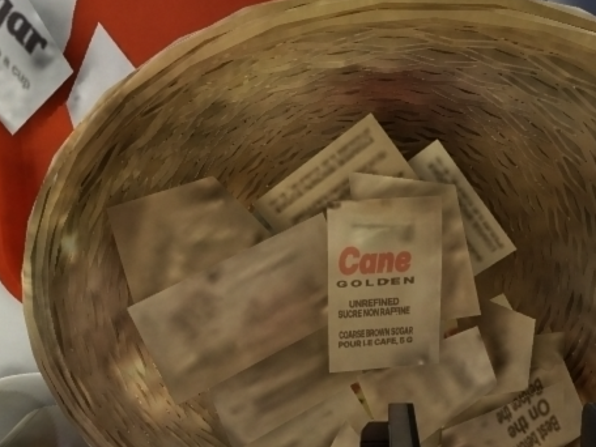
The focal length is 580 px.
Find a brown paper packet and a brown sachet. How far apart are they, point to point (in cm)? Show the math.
Brown paper packet: pixel (380, 320), depth ~ 20.7 cm
Brown sachet: pixel (242, 322), depth ~ 20.7 cm
Gap in the image plane ~ 4.9 cm
Depth gap = 20.7 - 20.7 = 0.0 cm
Total distance = sqrt(gap in the image plane**2 + depth gap**2) = sqrt(4.9**2 + 0.0**2) = 4.9 cm
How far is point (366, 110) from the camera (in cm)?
22.0
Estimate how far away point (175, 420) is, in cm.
24.9
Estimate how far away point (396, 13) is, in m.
0.127
